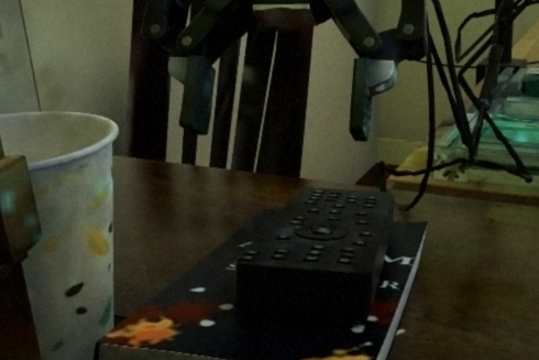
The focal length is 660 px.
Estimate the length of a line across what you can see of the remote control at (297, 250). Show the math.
Actual span ≈ 6.6 cm
Edge pixels: (247, 246), (384, 258)
Span in pixels = √((384 − 247)² + (258 − 246)²) = 138 px
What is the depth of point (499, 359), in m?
0.31
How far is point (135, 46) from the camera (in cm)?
106.1
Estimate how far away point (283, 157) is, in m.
0.93
